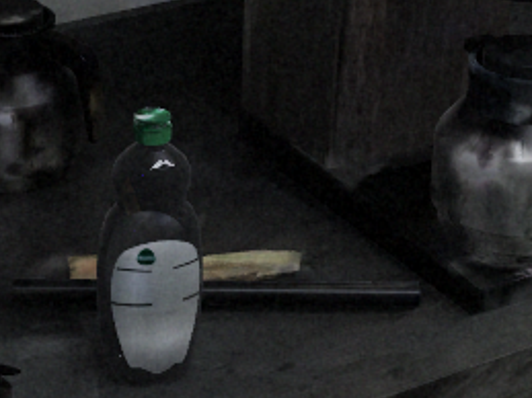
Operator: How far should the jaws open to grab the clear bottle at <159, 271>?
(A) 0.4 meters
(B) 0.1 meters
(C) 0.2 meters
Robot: B
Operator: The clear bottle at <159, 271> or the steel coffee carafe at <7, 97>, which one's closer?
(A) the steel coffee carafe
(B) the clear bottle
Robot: B
